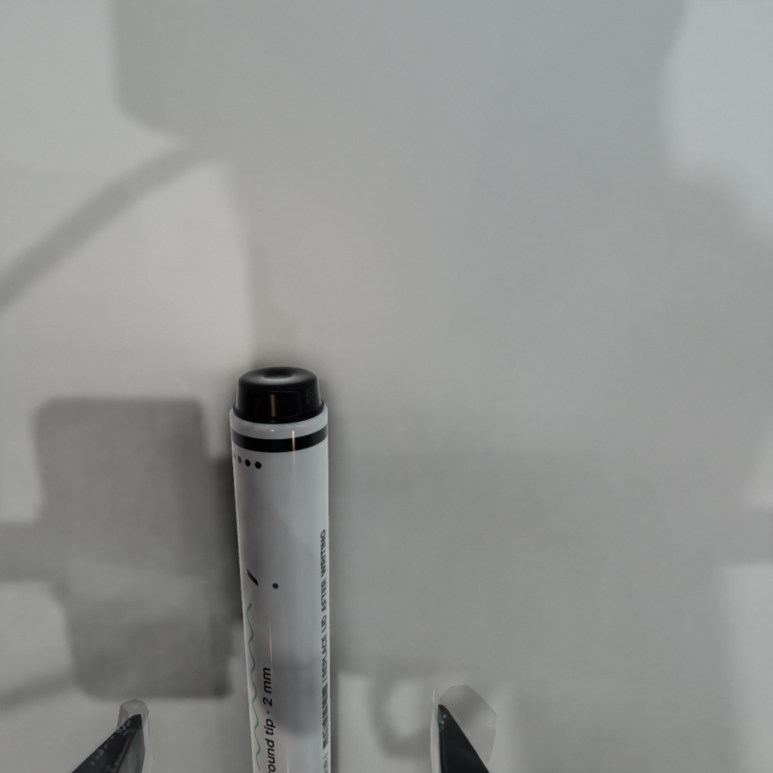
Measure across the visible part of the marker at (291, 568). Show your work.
Actual span ≈ 1.5 cm
Endpoints: (240, 570), (328, 568)
Span in pixels = √((328 - 240)² + (570 - 568)²) = 88 px
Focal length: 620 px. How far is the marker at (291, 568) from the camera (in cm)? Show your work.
Distance from the camera = focal length · actual span / span in pixels = 620 · 1.5 / 88 = 10.6 cm
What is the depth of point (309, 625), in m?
0.10
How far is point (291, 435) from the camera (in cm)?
9.3
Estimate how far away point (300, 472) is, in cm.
9.6
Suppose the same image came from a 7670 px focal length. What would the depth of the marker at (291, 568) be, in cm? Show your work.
Distance from the camera = focal length · actual span / span in pixels = 7670 · 1.5 / 88 = 130.7 cm
